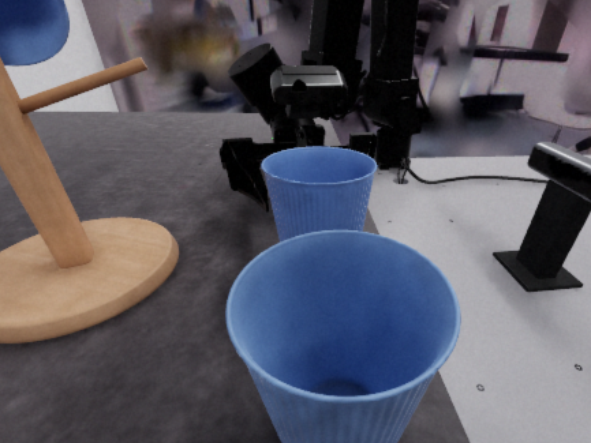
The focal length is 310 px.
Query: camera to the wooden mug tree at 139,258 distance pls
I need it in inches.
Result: About 12.1 in from the camera.
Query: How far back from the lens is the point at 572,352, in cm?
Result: 20.2 cm from the camera.
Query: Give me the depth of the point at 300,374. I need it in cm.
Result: Estimated at 18.1 cm.
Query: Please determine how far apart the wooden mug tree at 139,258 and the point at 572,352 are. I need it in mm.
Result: I'd say 367 mm.
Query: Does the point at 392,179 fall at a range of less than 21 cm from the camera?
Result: no
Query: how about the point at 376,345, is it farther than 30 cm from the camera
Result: no
